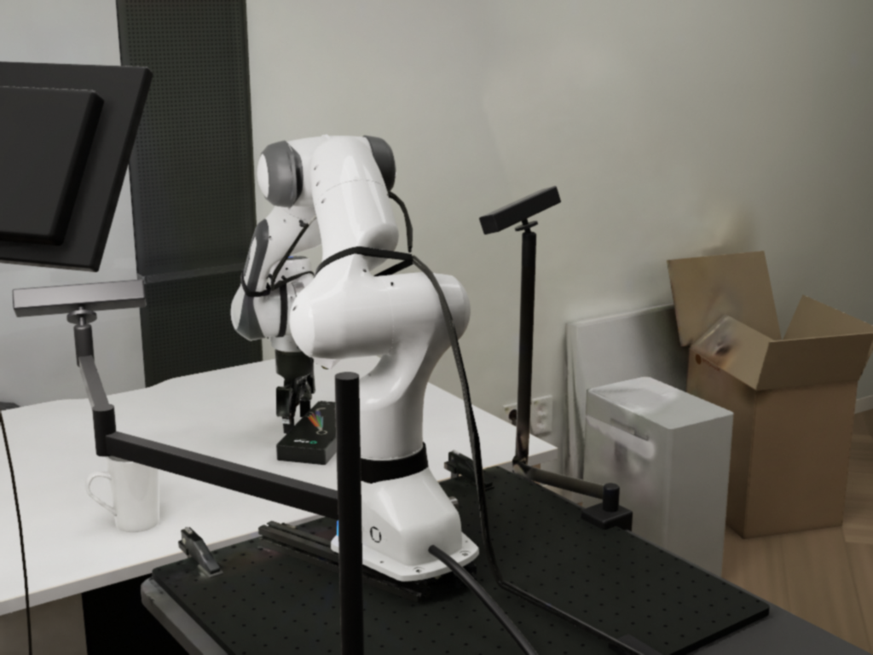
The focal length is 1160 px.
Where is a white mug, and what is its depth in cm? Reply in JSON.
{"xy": [136, 504], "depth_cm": 187.2}
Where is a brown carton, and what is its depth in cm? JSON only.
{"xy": [783, 378], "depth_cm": 332.1}
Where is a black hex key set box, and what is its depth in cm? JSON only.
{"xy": [319, 445], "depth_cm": 216.0}
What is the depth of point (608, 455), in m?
3.17
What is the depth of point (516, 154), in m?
3.33
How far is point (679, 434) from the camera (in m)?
2.95
